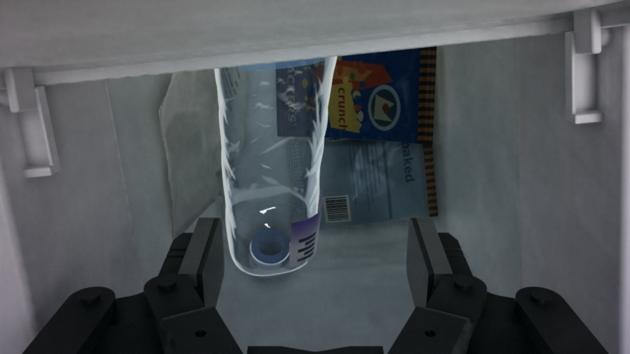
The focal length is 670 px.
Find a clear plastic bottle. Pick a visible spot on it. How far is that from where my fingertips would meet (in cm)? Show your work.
Where the fingertips would meet: at (315, 245), depth ~ 21.8 cm
Clear plastic bottle: at (258, 133), depth ~ 32.5 cm
Ahead = object depth - fingertip depth = 32.5 - 21.8 = 10.7 cm
Right of the fingertips ~ -2.8 cm
Down from the fingertips ~ -4.3 cm
Straight-line distance = sqrt(ahead**2 + right**2 + down**2) = sqrt(10.7**2 + (-2.8)**2 + (-4.3)**2) = 11.9 cm
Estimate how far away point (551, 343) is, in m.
0.152
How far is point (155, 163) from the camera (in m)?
0.336
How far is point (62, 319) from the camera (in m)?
0.160
